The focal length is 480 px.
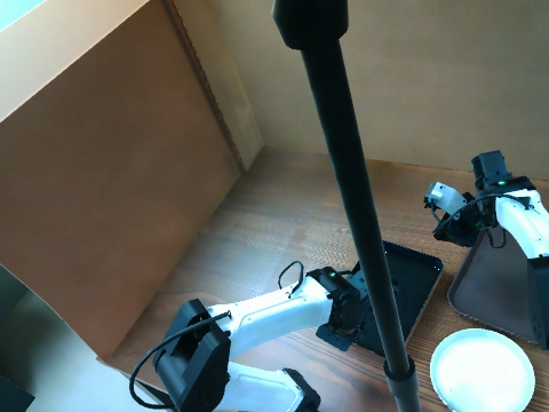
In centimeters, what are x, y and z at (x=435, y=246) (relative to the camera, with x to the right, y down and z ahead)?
(38.7, 9.8, 112.8)

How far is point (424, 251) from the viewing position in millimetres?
1128

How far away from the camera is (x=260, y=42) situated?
1283 millimetres

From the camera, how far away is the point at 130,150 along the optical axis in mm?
1151

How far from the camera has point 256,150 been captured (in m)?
1.572

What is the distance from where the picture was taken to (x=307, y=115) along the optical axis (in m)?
1.396

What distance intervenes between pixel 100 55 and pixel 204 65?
31.6 cm

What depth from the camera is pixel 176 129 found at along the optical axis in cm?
126.6

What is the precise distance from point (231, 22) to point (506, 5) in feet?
2.245

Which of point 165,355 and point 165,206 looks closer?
point 165,355

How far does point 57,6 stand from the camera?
1.047 m

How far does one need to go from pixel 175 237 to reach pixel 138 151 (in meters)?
0.273

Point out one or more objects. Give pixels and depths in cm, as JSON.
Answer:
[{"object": "white plate", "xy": [469, 358], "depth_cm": 91.7}]

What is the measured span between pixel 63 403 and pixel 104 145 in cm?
144.4

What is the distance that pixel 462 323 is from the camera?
97.9 cm

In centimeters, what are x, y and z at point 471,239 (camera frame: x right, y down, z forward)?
(38.9, 6.6, 91.9)

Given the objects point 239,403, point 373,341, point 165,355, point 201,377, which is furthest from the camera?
point 373,341

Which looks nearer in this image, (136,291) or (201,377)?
(201,377)
